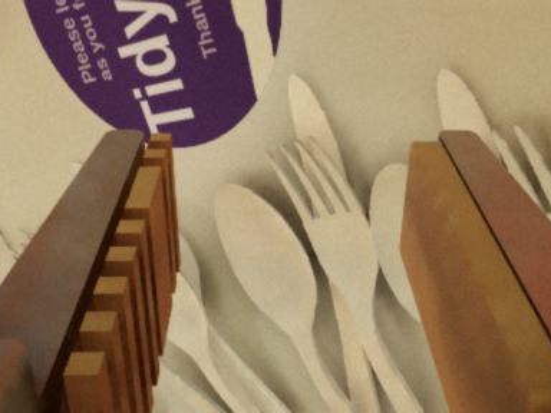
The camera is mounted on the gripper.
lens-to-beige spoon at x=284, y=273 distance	249 mm
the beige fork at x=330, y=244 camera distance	229 mm
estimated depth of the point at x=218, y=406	299 mm
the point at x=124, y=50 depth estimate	250 mm
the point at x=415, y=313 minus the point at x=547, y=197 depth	31 mm
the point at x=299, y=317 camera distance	245 mm
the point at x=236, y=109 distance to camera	233 mm
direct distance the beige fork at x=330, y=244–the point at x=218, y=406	110 mm
